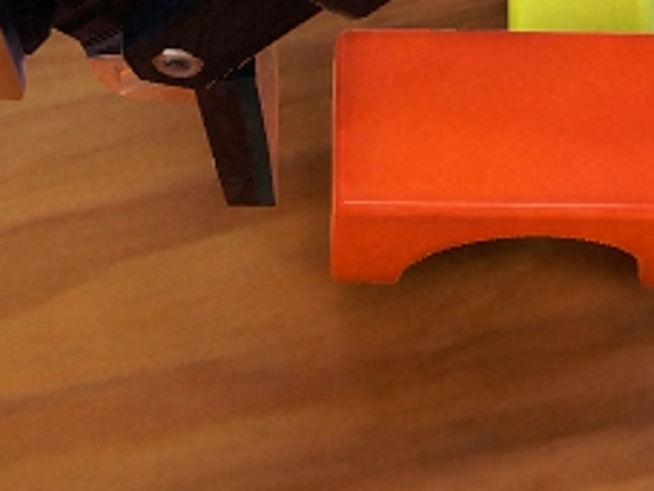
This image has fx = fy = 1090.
* **the red-orange arch block near (649,136) to the surface at (265,153) straight line:** 0.056 m.
* **the surface at (626,81) depth:** 0.156 m.
* **line length the surface at (405,67) to the surface at (471,122):** 0.013 m.
* **the surface at (388,119) z-depth:** 0.153 m.
* **the red-orange arch block near (649,136) depth estimate:** 0.153 m.
* **the surface at (265,153) range from camera:** 0.137 m.
* **camera depth of the surface at (357,84):** 0.155 m.
* **est. distance the surface at (357,84) to the surface at (626,81):** 0.039 m.
